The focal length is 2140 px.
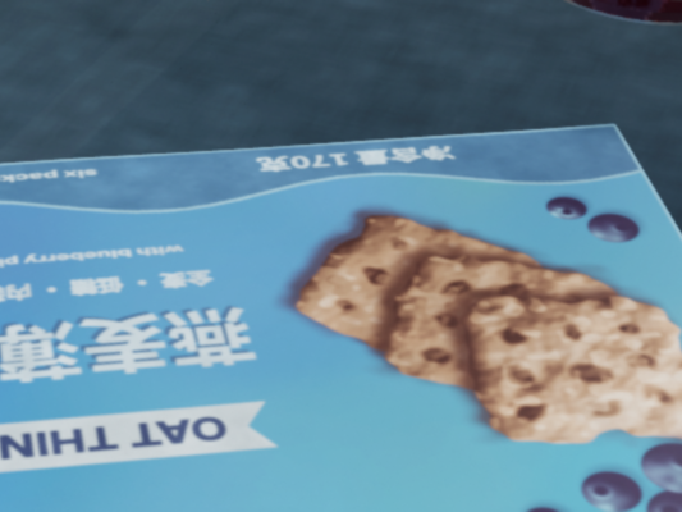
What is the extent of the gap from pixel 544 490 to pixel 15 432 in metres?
0.087

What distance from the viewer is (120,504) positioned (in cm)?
34.1

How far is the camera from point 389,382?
37.1 cm

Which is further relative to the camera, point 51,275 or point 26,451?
point 51,275

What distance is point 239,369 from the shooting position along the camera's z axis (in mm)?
371

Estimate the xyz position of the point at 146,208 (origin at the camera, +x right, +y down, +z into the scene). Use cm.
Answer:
(-3.7, -0.9, 41.1)

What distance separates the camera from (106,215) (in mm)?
408

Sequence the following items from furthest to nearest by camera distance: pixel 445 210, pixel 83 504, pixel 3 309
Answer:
pixel 445 210 → pixel 3 309 → pixel 83 504

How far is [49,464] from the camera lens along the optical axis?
0.348 m

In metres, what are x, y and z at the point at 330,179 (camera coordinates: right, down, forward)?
(-0.002, -0.015, 0.423)

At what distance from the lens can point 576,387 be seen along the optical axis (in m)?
0.372

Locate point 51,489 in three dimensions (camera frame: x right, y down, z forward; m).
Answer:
(-0.046, 0.037, 0.343)

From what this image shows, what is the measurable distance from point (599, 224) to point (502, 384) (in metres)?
0.056

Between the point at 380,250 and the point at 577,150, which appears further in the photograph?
the point at 577,150

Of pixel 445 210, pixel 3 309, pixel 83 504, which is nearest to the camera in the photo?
pixel 83 504

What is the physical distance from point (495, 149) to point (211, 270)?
73 mm

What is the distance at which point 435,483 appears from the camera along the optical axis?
34.9 cm

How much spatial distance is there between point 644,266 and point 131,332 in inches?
3.86

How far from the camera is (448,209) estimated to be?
1.367 feet

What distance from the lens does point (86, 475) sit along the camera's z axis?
346 millimetres

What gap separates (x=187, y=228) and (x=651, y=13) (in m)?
0.098

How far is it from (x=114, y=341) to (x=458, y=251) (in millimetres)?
70
